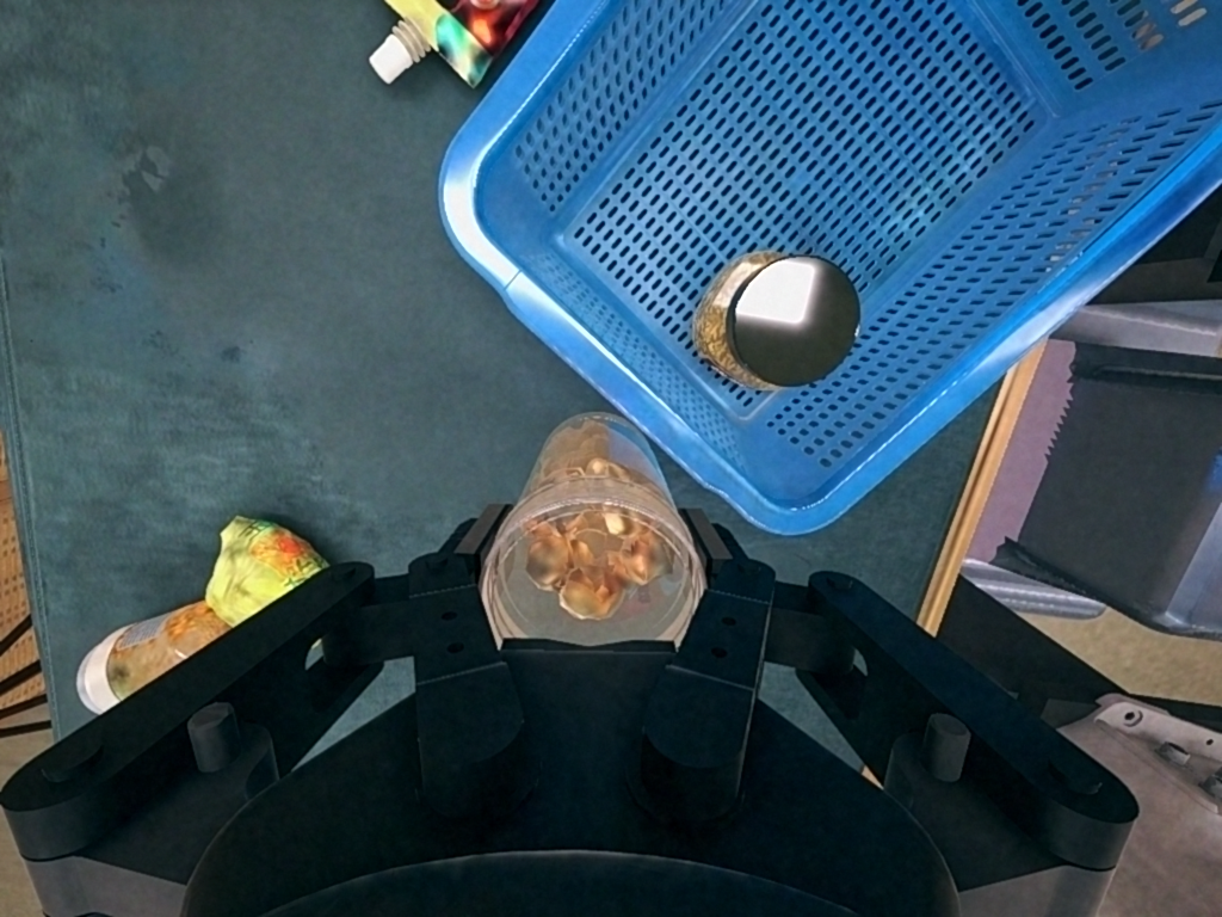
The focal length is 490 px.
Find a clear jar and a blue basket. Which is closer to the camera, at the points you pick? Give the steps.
Clear jar: at (602, 456), depth ~ 14.6 cm
Blue basket: at (1189, 77), depth ~ 25.2 cm
Comparison: 14.6 < 25.2
Answer: clear jar
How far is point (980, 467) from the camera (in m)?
0.38
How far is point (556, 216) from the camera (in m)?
0.31
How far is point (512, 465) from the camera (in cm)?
36.9
